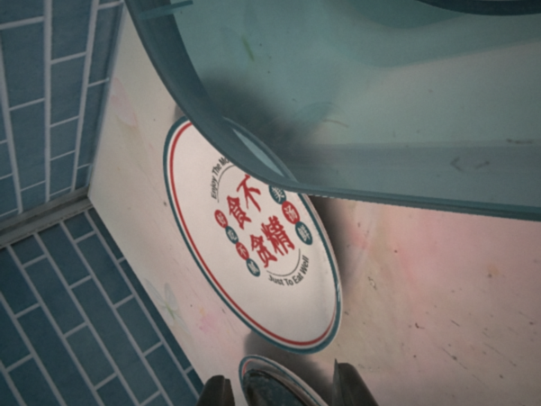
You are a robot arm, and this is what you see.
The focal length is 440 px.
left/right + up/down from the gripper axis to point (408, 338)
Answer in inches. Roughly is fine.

right by 3 inches, then down by 5 inches

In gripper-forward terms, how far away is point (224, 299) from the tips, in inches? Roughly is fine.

~9 inches

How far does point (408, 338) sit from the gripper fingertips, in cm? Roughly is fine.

~20 centimeters

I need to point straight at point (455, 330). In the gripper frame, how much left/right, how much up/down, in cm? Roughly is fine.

right by 10 centimeters, then down by 10 centimeters

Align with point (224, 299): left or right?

left

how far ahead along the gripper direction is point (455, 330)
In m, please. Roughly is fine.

~0.11 meters

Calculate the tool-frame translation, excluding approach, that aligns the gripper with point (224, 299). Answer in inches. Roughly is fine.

left by 2 inches, then down by 8 inches

